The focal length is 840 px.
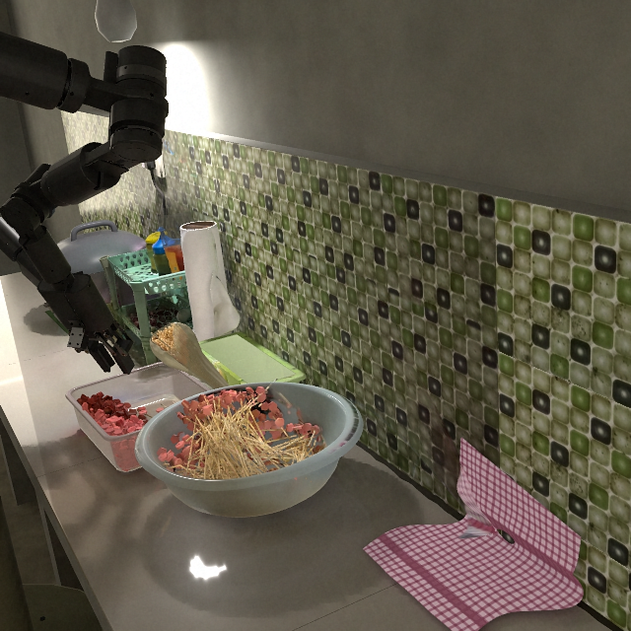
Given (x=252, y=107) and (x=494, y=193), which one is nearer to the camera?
(x=494, y=193)

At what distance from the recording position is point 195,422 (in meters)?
1.418

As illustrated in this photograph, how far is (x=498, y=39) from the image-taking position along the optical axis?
99.2cm

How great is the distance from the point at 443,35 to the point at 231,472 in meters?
0.689

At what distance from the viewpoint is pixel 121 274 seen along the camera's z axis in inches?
78.16

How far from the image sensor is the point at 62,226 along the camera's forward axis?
3.357 m

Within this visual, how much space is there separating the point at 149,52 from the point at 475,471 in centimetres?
71.2

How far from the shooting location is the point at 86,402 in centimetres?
154.1

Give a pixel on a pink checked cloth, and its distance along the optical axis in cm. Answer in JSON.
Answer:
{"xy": [485, 570], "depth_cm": 111.1}

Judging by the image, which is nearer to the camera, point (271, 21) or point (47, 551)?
point (271, 21)

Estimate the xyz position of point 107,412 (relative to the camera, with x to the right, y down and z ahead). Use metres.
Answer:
(-0.383, 0.179, 1.559)

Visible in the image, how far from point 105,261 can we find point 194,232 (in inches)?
15.00

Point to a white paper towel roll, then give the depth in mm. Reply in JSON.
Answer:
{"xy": [204, 247], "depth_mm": 1792}

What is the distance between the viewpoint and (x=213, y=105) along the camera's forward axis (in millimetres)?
1797

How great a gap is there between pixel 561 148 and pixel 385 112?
0.353 meters

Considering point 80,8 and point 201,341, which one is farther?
point 80,8

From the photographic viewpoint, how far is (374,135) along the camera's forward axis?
1.275 meters

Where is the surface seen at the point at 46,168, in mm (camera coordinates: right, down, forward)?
(-408, -224, 1282)

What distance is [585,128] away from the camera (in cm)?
90.8
